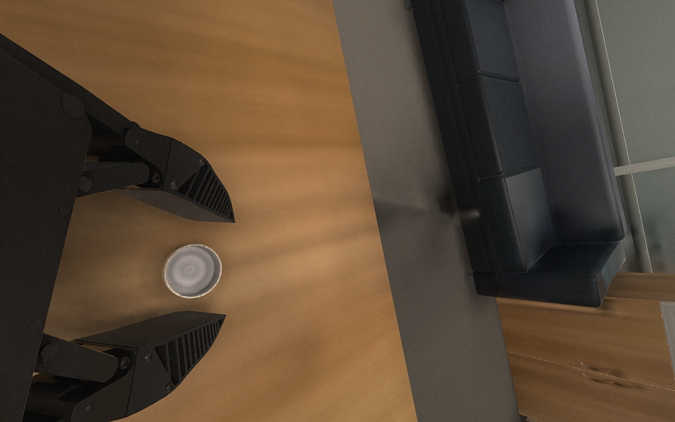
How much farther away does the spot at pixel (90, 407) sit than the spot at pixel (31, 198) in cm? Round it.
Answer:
3 centimeters
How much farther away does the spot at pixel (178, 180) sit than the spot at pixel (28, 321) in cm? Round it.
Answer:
6 centimeters
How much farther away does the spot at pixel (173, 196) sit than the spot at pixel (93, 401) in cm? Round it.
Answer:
4 centimeters
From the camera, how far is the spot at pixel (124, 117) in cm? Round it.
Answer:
10 centimeters
